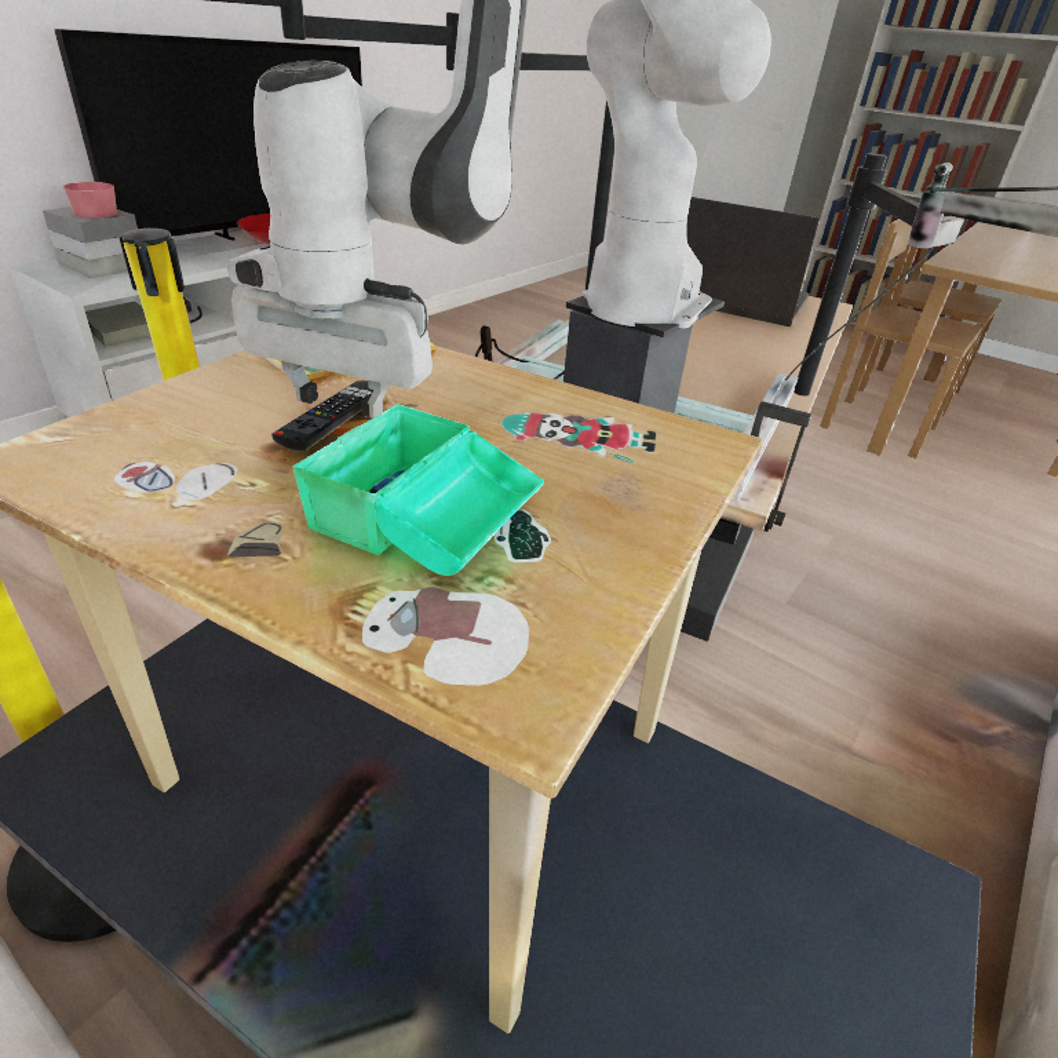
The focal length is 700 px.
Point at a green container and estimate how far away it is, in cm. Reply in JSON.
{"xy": [458, 509], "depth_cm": 57.6}
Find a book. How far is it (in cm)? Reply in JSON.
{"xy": [95, 265], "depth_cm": 217.4}
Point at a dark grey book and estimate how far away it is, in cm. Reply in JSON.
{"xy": [81, 229], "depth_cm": 210.0}
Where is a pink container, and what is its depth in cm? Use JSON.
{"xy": [79, 197], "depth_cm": 209.6}
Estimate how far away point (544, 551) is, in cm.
57.0
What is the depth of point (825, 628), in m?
1.97
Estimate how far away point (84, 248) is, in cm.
213.2
